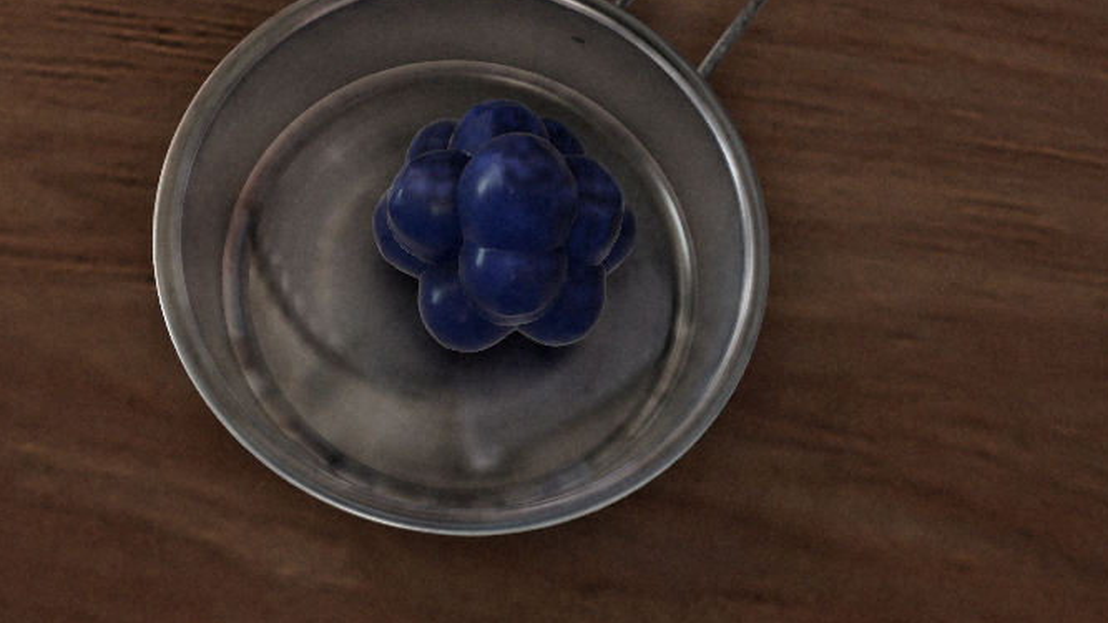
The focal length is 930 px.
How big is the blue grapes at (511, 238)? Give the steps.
Real size ~ 4.7 cm
Opposite edges: (439, 119), (574, 342)
Size in pixels = sqrt((574 - 439)**2 + (342 - 119)**2) = 261 px
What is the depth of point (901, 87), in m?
0.202
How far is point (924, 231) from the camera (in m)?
0.192
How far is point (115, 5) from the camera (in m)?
0.190
